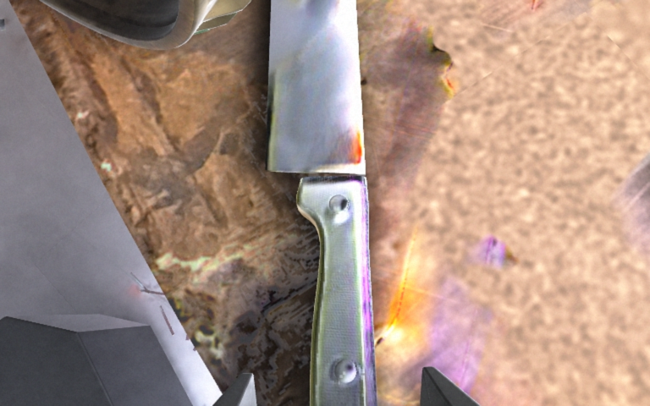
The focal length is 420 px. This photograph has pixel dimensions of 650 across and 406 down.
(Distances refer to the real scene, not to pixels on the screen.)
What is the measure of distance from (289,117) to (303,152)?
0.013m

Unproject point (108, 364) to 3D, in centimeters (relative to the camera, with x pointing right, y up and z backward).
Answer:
(-25.8, -19.2, -49.6)

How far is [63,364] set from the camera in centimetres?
46.5

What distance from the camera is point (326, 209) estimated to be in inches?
4.84

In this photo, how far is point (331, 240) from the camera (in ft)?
0.396

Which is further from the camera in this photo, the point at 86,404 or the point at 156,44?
the point at 86,404

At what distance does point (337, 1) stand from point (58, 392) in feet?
1.682

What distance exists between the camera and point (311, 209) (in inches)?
4.84

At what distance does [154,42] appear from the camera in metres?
0.124

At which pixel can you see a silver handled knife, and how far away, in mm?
(301, 35), 146 mm

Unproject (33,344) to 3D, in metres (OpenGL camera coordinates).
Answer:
(-0.330, -0.160, -0.470)

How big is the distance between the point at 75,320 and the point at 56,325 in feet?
0.246

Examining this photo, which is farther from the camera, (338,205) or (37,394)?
(37,394)

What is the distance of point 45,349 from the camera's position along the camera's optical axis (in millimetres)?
469

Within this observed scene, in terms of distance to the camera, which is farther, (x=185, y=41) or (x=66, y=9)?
(x=66, y=9)

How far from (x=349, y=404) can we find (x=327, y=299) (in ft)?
0.091

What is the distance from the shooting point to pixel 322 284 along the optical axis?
0.118 m

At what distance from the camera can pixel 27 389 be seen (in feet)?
1.503
